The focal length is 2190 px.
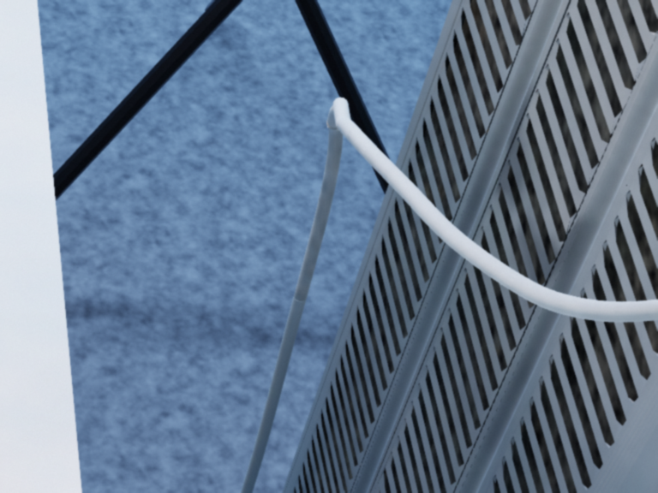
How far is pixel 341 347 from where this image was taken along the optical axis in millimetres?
1482

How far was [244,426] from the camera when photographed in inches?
78.82

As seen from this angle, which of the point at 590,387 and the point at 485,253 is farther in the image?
the point at 590,387

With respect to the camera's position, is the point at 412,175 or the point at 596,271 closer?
the point at 596,271

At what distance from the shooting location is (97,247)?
2.10 meters

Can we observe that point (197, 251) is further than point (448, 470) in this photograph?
Yes

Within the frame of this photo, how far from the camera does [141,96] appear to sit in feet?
6.40

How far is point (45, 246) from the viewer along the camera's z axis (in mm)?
1110

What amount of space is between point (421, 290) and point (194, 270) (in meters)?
0.82

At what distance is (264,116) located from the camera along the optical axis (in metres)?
2.27

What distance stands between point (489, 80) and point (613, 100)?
0.499 feet

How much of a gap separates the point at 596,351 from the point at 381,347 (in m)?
0.33

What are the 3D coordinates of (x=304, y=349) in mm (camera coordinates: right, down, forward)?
(-23, 98, 2076)

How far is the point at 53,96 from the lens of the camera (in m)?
2.22

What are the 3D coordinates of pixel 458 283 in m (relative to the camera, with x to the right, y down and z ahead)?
(0.074, 0.021, 1.248)

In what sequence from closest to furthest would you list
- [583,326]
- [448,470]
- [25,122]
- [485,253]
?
[485,253] → [583,326] → [25,122] → [448,470]

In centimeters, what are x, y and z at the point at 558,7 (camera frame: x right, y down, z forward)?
(11.6, -12.1, 111.0)

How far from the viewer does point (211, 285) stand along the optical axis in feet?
6.90

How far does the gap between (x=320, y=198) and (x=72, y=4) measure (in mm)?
1024

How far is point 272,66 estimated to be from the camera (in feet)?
7.61

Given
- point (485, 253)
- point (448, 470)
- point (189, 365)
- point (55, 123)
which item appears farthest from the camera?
point (55, 123)

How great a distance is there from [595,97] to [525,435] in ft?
0.66

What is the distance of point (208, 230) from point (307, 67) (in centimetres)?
26.8
